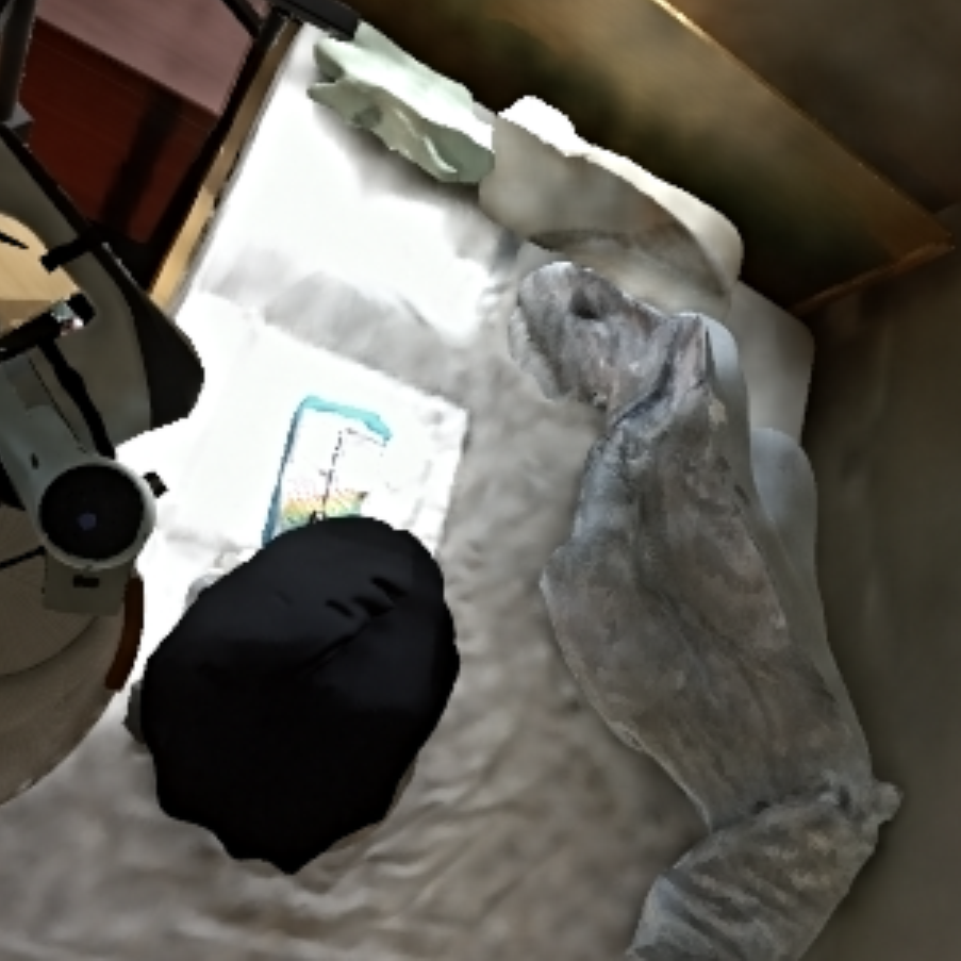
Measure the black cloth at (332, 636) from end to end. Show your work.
Real size ≈ 55.5 cm
Endpoints: (204, 829), (404, 530)
Apparent size = sqrt((404 - 204)^2 + (829 - 530)^2) = 360 px
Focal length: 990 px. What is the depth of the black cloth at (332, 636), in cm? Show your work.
Distance from the camera = focal length * real size / apparent size = 990 * 55.5 / 360 = 152.6 cm
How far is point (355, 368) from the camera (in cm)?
182.1
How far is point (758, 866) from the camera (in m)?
1.859
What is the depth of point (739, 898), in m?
1.848
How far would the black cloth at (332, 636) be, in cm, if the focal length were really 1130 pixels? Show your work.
Distance from the camera = focal length * real size / apparent size = 1130 * 55.5 / 360 = 174.2 cm
